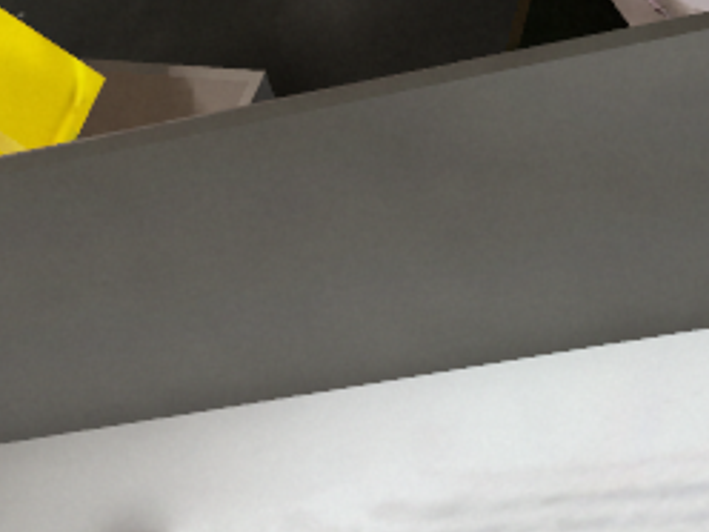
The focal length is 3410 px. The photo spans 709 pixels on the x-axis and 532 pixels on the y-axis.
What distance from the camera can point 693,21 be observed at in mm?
441

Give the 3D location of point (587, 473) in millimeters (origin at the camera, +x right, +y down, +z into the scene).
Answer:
(32, 29, 474)

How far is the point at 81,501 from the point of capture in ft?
1.692

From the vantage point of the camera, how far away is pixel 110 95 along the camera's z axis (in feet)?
2.608

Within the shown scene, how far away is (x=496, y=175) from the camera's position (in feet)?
1.529

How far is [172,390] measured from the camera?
0.513 m

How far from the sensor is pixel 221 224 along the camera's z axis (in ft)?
1.589

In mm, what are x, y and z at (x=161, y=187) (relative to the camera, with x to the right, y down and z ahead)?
(-27, -11, 481)

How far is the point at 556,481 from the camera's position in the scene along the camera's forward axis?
47.6cm

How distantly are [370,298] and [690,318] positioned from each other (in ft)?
0.151

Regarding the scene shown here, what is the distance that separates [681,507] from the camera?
18.27 inches

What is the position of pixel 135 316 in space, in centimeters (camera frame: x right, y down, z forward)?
(-3.2, 0.7, 50.2)

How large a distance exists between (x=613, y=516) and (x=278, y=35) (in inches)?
15.92

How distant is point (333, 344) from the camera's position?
1.633 feet
